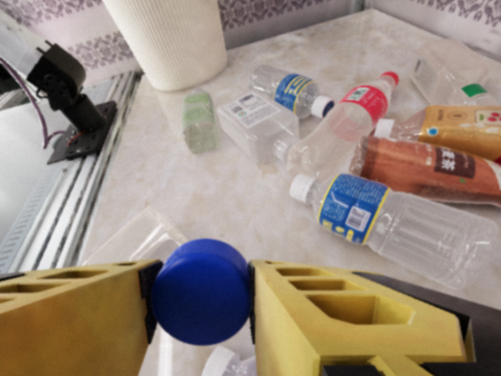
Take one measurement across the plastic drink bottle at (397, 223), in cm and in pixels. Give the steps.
Actual size ~ 6.0 cm
Opposite edges: (386, 257), (407, 193)
Size in pixels = sqrt((407 - 386)**2 + (257 - 193)**2) = 67 px
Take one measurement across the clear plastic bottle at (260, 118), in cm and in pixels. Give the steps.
Actual size ~ 8.7 cm
Opposite edges: (236, 143), (277, 102)
Size in pixels = sqrt((277 - 236)**2 + (143 - 102)**2) = 58 px
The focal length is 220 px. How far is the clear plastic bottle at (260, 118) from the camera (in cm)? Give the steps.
Depth = focal length * actual size / size in pixels = 220 * 8.7 / 58 = 33.0 cm
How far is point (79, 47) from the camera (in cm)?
65.0
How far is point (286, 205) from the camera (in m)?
0.283
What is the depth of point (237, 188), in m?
0.317
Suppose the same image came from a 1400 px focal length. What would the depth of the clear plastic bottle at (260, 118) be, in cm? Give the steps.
Depth = focal length * actual size / size in pixels = 1400 * 8.7 / 58 = 210.0 cm
